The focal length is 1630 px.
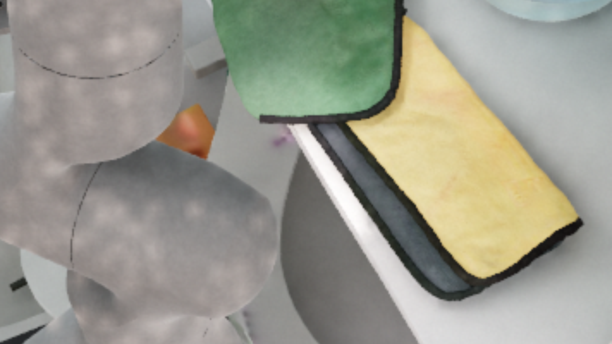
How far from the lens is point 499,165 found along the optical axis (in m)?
1.54

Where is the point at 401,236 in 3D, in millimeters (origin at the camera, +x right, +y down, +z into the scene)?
(89, 60, 1526)

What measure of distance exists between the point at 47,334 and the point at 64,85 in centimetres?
45.4

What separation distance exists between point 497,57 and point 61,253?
0.62m

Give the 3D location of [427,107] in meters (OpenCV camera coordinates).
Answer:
(0.117, -0.062, 1.574)

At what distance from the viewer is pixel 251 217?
44.69 inches

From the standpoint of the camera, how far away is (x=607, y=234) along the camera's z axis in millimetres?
1530

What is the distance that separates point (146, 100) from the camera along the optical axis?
1.04 metres

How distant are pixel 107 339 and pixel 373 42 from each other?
18.50 inches

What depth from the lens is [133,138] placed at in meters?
1.06

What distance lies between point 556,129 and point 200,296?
566 mm

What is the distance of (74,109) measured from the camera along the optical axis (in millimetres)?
1030

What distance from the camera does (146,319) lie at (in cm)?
120.6

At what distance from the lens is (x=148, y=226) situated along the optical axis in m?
1.13

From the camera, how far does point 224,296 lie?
3.724 feet

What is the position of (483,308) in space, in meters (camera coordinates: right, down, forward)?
(0.163, 0.125, 1.501)
